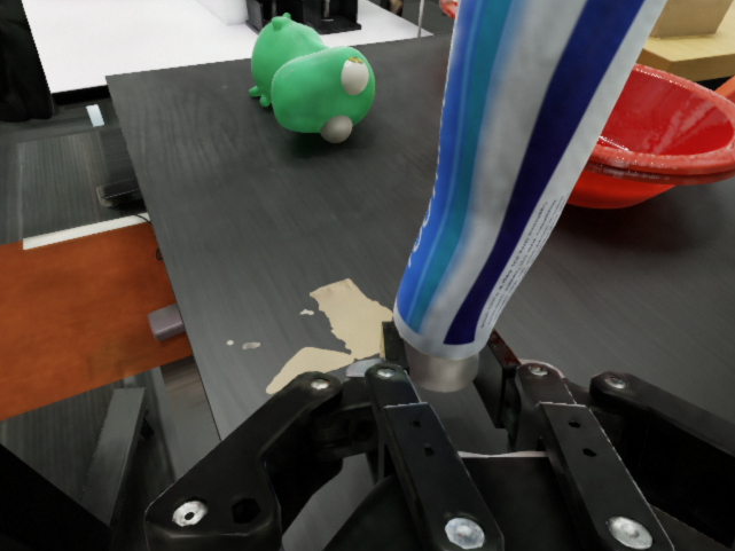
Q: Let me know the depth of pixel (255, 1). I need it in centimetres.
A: 74.6 centimeters
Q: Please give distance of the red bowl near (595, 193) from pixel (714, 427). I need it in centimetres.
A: 20.7 centimeters
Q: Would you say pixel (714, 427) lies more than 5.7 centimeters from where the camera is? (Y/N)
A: Y
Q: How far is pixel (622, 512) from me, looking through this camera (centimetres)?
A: 7.3 centimeters
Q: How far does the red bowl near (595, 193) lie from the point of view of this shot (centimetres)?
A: 28.0 centimeters
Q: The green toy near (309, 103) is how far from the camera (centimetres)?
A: 30.1 centimeters
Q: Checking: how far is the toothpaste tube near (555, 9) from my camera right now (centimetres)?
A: 7.3 centimeters
